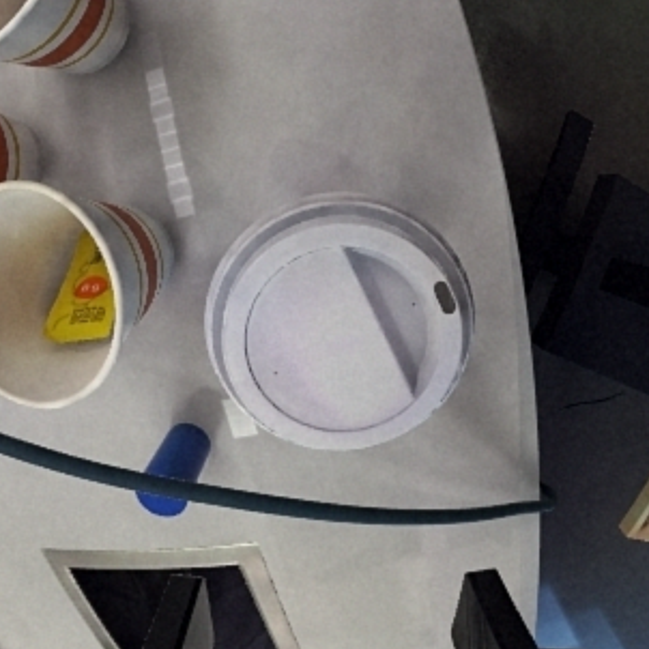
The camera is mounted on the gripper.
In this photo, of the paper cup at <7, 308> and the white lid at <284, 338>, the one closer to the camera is the white lid.
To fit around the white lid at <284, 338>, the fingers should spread 8.5 centimeters.
